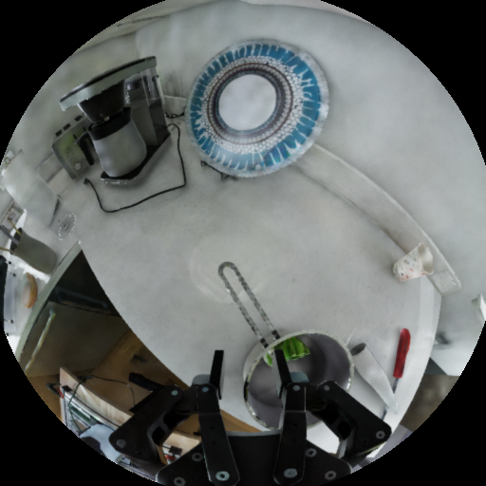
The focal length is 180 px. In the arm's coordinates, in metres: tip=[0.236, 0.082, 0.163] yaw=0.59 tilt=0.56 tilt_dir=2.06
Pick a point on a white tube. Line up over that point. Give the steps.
White tube: at (369, 368)
Where the gripper would land: (239, 337)
Offset right in the picture ≈ 0.270 m
Offset up in the picture ≈ -0.105 m
Picture right, in the arm's axes = (cos(yaw), sin(yaw)) = (cos(0.59), sin(0.59)) = (0.831, 0.556)
Picture up, in the arm's axes = (-sin(yaw), cos(yaw)) = (-0.556, 0.831)
Move = offset right · picture right + offset up · picture up = 0.270 · (0.831, 0.556) + (-0.105) · (-0.556, 0.831) = (0.283, 0.063) m
Goal = tip + move = (0.236, 0.082) + (0.283, 0.063) = (0.519, 0.145) m
Length of the move = √(0.283² + 0.063²) = 0.290 m
Lined up before moving (within 0.02 m)? 0.290 ≥ 0.02, so no
